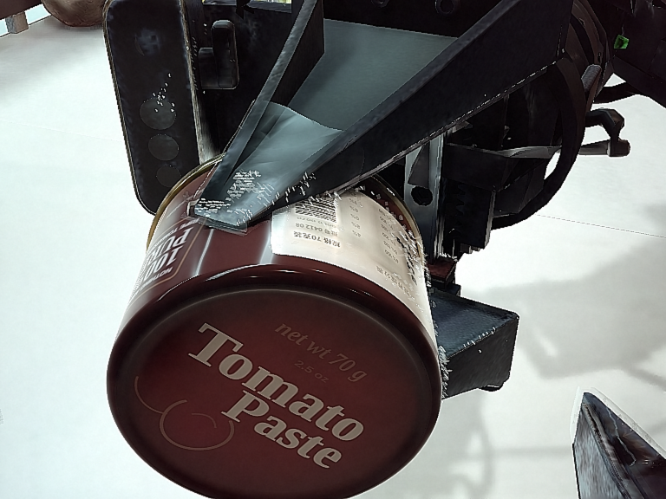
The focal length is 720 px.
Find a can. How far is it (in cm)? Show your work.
Position in the image: (226, 412)
Edge pixels: (123, 315), (445, 354)
Size in pixels = sqrt((445 - 123)^2 + (354 - 315)^2) = 324 px
Physical size: about 4.8 cm
Distance from the camera = focal length * physical size / size in pixels = 720 * 4.8 / 324 = 10.7 cm
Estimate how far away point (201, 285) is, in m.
0.098
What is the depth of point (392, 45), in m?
0.149
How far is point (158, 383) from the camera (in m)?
0.109
